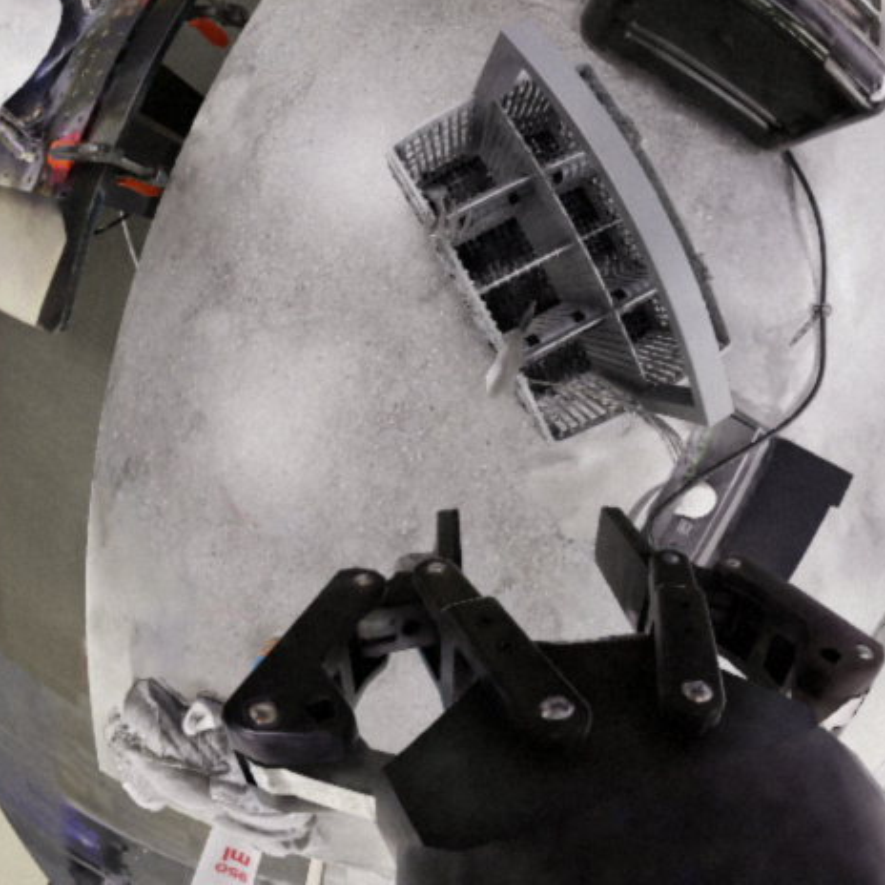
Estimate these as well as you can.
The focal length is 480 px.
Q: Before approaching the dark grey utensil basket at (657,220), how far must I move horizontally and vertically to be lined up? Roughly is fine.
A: Right 2in and up 5in.
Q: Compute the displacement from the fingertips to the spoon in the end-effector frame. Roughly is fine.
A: Left 0in, up 2in and forward 3in.
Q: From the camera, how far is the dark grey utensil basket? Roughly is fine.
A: 7in.
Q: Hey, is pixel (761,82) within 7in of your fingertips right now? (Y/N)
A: N.
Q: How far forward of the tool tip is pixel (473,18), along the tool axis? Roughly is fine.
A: 10in.
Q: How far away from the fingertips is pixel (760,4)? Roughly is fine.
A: 14in.
